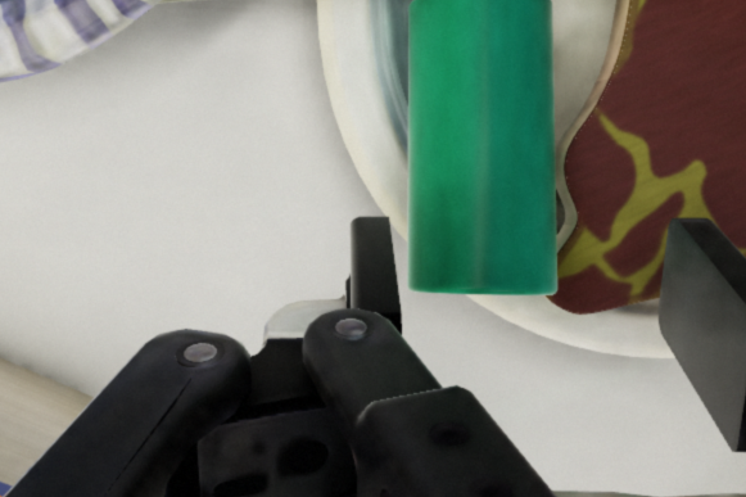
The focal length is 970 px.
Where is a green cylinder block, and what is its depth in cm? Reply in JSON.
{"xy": [457, 122], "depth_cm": 18.6}
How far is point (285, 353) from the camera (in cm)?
12.7
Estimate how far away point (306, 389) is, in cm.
11.9
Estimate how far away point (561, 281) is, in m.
0.201
